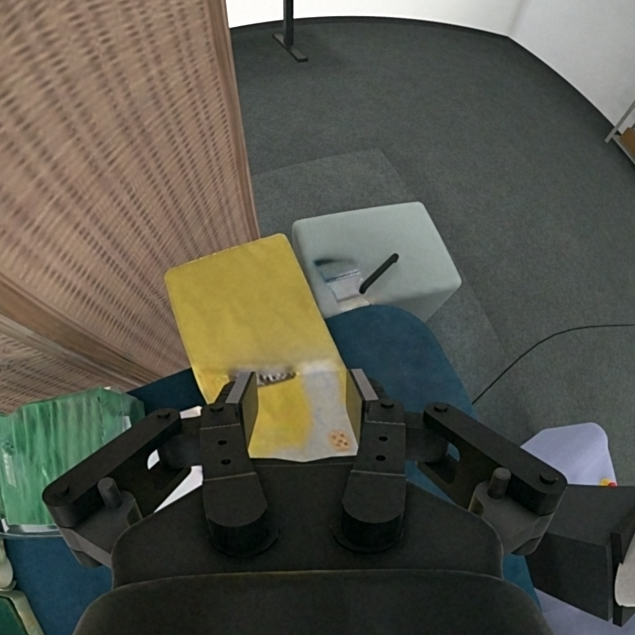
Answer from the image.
Is it the point at <267, 372> or the point at <264, 466> that's farther from the camera? Answer in JSON. Answer: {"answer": "point at <267, 372>"}
Measure how much further back the point at <452, 225> is relative to the point at <228, 265>. Measure in cm. Answer in JSON. Answer: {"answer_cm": 103.8}
From this vantage point, how far off is the point at <33, 402> (cm)? Answer in JSON. Answer: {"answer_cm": 16.9}
Which is the closer of the two, the point at <484, 297> or the point at <327, 103>? Answer in JSON. Answer: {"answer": "point at <484, 297>"}
Based on this photo, what's the distance between the point at <327, 103> and the point at <452, 225> (cm)? Answer in JSON. Answer: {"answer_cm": 100.5}
